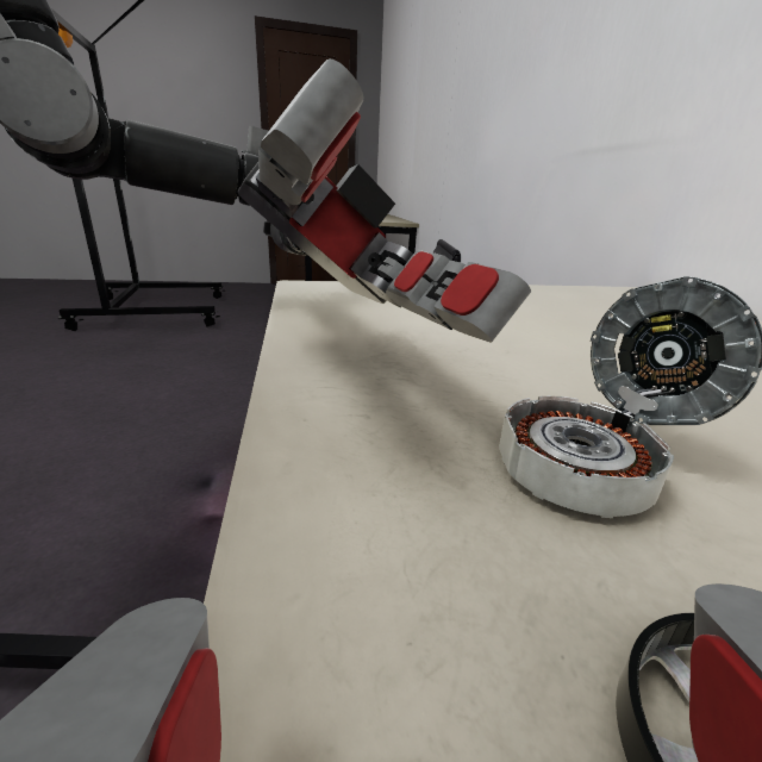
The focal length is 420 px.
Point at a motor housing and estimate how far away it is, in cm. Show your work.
Position in the image: (631, 464)
Opposite edges: (539, 498), (740, 297)
Size in the image = sqrt((740 - 539)**2 + (498 - 297)**2) = 284 px
Actual size ~ 16.3 cm
Depth = focal length * actual size / size in the image = 420 * 16.3 / 284 = 24.1 cm
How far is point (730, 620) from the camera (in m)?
0.083
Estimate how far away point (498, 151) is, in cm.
161.9
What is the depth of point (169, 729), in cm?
6.4
